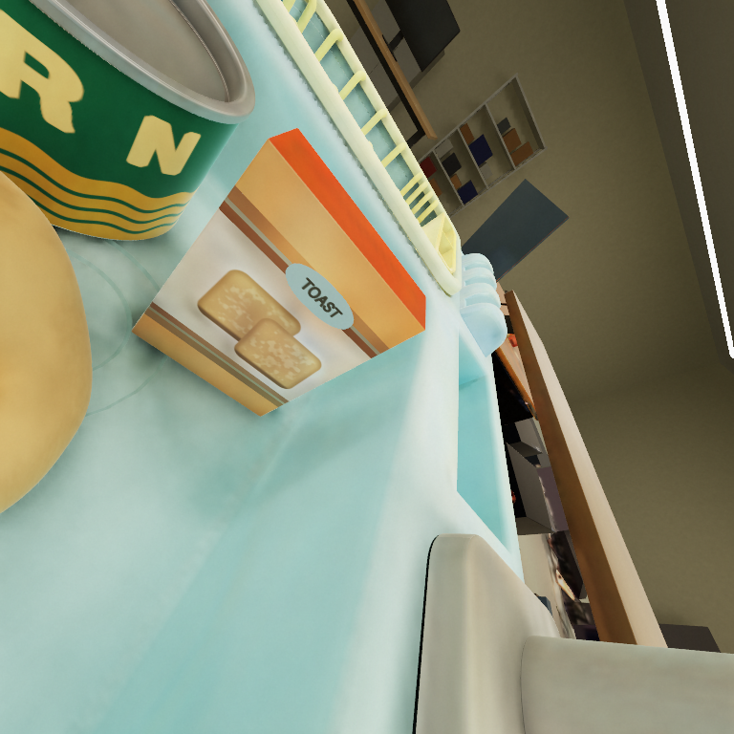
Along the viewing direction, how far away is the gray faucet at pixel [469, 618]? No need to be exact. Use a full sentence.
Relative to the camera, the gray faucet at pixel [469, 618] sits at a depth of 5 centimetres.
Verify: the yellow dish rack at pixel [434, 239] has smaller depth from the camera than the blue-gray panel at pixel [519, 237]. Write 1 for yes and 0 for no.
1
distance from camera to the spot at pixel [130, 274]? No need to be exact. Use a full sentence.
The spot at pixel [130, 274] has a depth from the camera of 10 centimetres.
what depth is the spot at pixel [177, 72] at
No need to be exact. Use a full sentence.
The spot at pixel [177, 72] is at a depth of 8 centimetres.
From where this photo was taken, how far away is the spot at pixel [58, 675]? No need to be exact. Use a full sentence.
The spot at pixel [58, 675] has a depth from the camera of 6 centimetres.
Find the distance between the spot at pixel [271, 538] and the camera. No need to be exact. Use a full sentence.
The distance from the camera to the spot at pixel [271, 538] is 7 centimetres.
